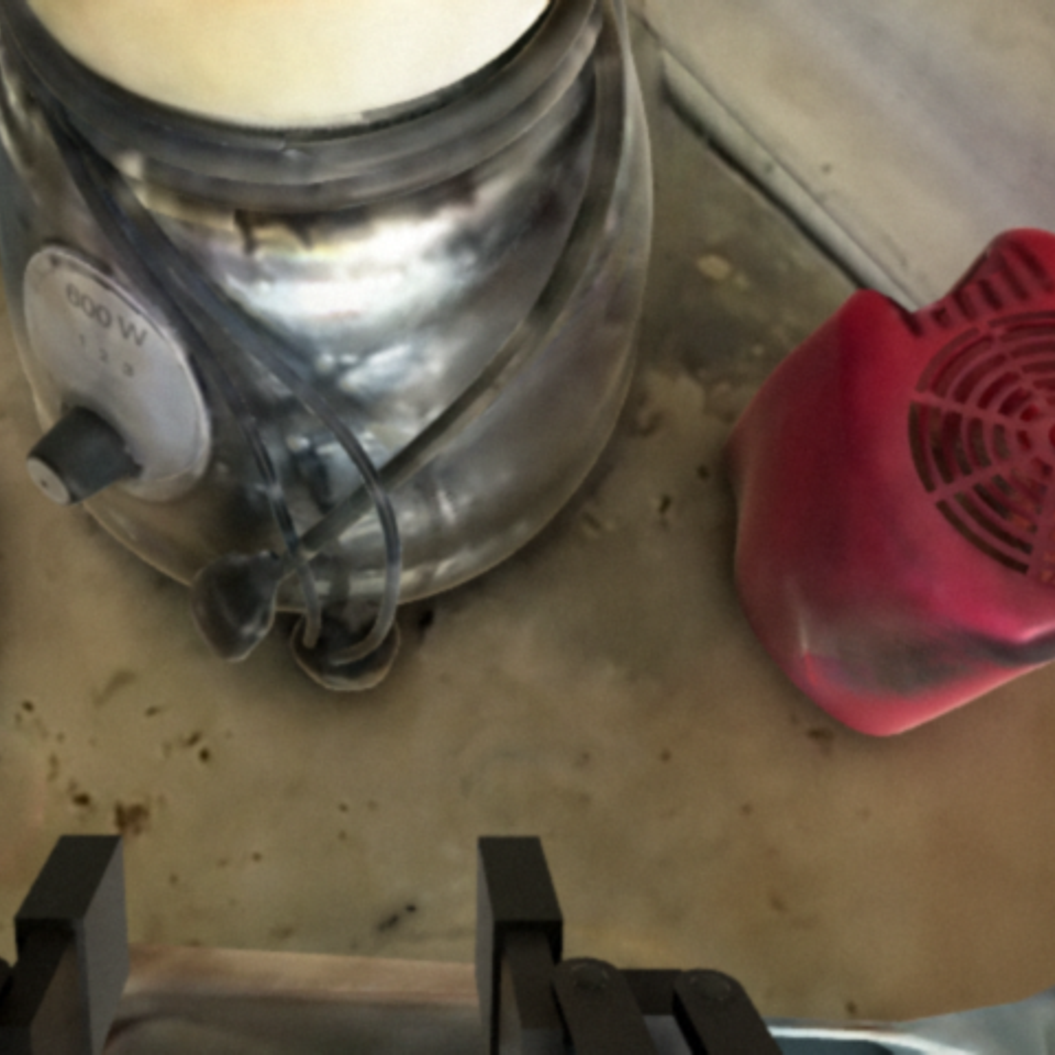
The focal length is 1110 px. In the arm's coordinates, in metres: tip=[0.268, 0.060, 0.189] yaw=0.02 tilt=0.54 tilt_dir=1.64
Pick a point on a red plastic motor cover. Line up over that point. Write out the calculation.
Red plastic motor cover: pixel (946, 609)
Spot straight below the gripper: (366, 901)
Gap right in the image ≈ 0.126 m
Gap up in the image ≈ 0.058 m
Image right, in the arm's axes = (cos(yaw), sin(yaw)) = (cos(0.02), sin(0.02)) = (1.000, 0.020)
Image up, in the arm's axes = (-sin(yaw), cos(yaw)) = (-0.020, 1.000)
Move = gap right × image right + gap up × image up = 0.126 × (1.000, 0.020) + 0.058 × (-0.020, 1.000) = (0.125, 0.061) m
Target = tip + move = (0.268, 0.060) + (0.125, 0.061) = (0.393, 0.121) m
Length of the move = √(0.125² + 0.061²) = 0.139 m
Lined up to begin with (within 0.02 m)? 0.139 ≥ 0.02, so no
